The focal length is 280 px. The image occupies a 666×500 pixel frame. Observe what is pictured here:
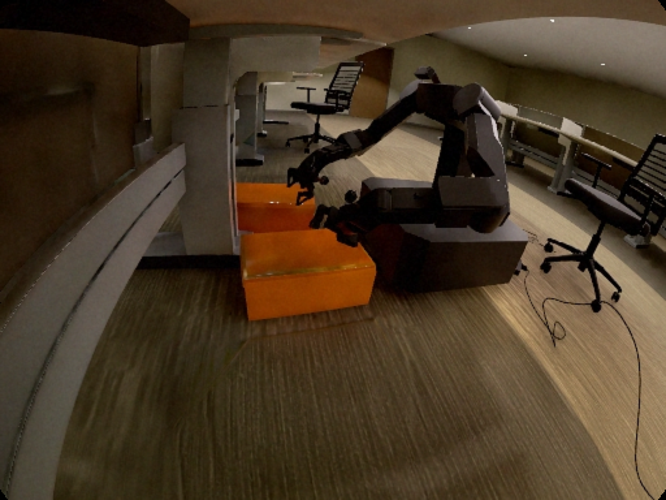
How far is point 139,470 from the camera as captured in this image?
14.69 inches

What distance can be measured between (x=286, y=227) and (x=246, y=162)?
1232 mm

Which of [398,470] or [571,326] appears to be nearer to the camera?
[398,470]

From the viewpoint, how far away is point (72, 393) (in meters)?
0.23

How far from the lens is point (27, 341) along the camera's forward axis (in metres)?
0.16

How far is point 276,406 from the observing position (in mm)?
591

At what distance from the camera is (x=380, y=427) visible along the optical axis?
0.57 m

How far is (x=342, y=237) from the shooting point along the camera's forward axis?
0.76 metres

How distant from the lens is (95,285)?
0.33m

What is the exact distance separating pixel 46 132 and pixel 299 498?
88.5 cm

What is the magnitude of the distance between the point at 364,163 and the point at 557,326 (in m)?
2.14

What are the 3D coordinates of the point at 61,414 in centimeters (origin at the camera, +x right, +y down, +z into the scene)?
(-34.0, 20.7, 19.1)

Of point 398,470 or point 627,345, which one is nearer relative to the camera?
point 398,470

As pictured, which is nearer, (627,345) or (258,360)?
(258,360)

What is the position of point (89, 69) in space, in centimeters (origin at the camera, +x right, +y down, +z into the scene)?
(-58.6, -43.3, 39.6)

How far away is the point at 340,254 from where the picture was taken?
88.2 centimetres

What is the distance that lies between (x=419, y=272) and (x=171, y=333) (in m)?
0.80
